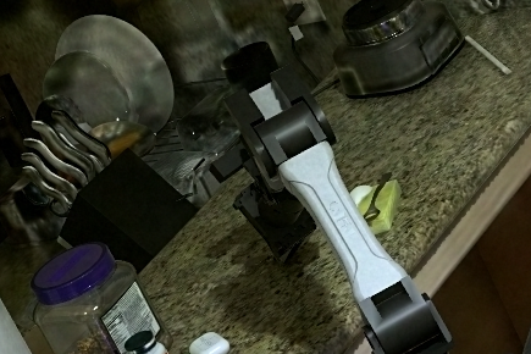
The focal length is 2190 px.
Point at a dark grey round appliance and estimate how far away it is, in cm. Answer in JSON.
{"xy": [399, 29], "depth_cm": 337.6}
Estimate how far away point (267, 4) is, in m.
3.759
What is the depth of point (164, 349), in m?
2.767
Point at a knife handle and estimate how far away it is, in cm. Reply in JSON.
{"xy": [57, 164], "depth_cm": 341.0}
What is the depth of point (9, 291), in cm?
369.1
